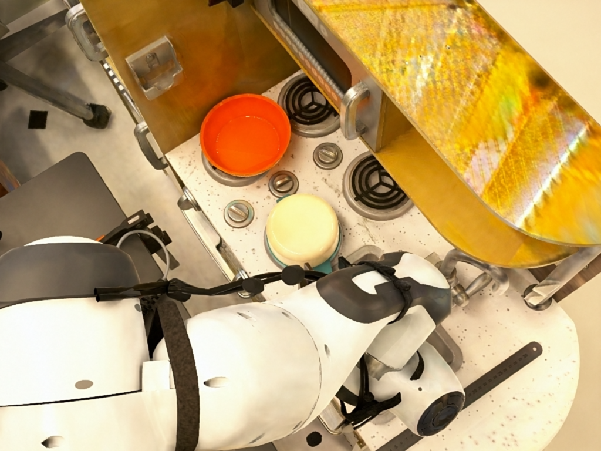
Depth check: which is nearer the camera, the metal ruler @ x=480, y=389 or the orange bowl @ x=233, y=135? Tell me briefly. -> The metal ruler is closer to the camera.
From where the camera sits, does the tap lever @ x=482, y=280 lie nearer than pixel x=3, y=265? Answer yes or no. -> no
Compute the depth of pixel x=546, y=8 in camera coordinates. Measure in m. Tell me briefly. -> The camera is 1.959 metres from pixel x=546, y=8.
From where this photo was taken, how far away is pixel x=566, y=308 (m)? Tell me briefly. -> 1.648 metres or so.
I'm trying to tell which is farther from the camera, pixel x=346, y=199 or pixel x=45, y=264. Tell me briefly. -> Pixel x=346, y=199 is more distant.
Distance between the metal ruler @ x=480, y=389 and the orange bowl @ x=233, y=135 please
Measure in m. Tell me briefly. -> Just about 0.600 metres.
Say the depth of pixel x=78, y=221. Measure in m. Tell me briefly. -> I'd say 1.011 metres.
